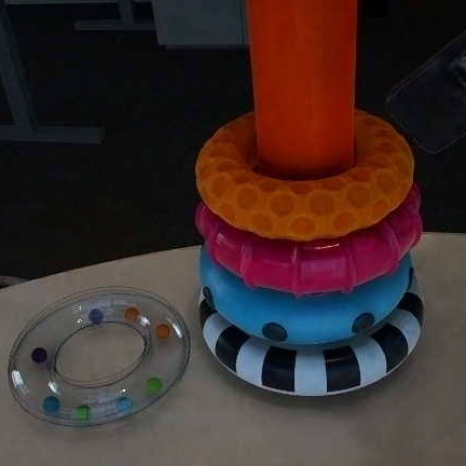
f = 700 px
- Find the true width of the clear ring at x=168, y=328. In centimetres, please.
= 8.1
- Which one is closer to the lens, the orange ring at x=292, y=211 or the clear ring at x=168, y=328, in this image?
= orange ring
